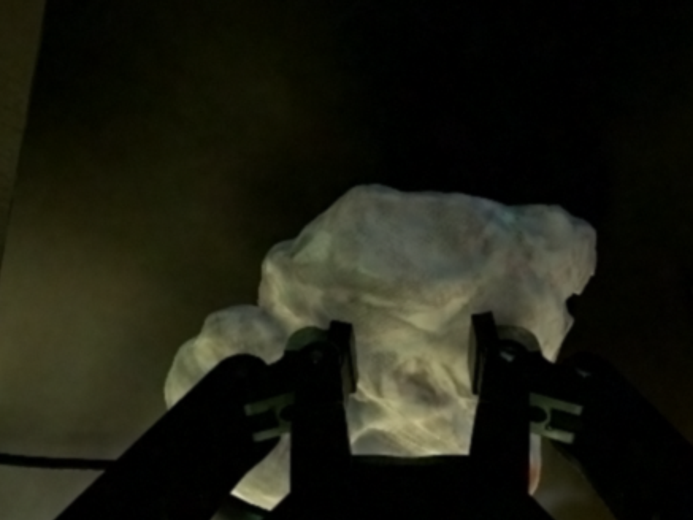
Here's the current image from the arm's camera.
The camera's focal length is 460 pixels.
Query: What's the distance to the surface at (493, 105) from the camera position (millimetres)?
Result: About 154 mm.
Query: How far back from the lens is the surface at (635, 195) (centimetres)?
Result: Roughly 17.0 cm.
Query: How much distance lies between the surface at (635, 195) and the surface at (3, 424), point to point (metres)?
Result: That's roughly 0.406 m.
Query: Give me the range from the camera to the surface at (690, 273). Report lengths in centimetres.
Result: 19.3 cm from the camera.
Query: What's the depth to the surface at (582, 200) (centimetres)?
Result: The camera is 17.5 cm from the surface at (582, 200).
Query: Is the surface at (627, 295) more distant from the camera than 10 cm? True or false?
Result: True.
